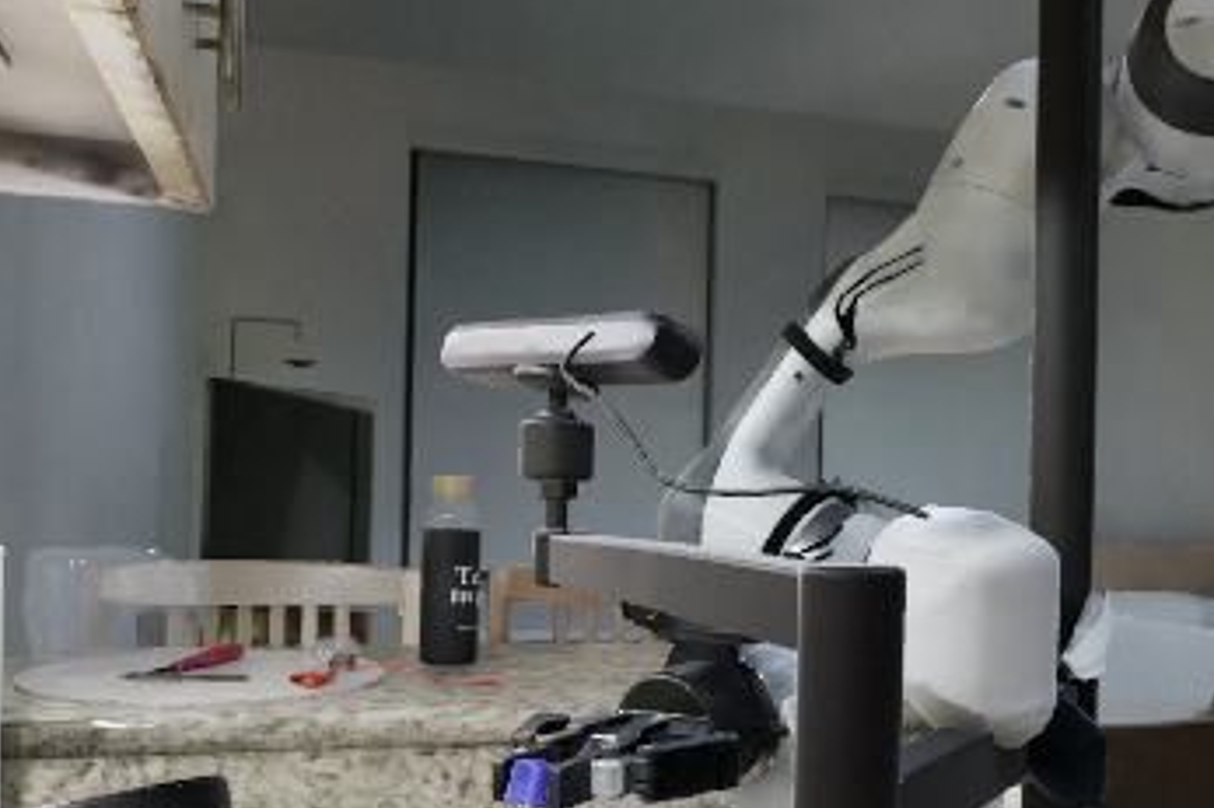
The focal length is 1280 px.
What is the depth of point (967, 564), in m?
0.45
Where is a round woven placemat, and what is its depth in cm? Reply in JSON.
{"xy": [187, 694], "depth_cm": 127.5}
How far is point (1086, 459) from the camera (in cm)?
54.7
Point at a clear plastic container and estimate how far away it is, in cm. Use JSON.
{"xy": [120, 617], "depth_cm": 143.2}
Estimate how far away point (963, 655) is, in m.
0.44
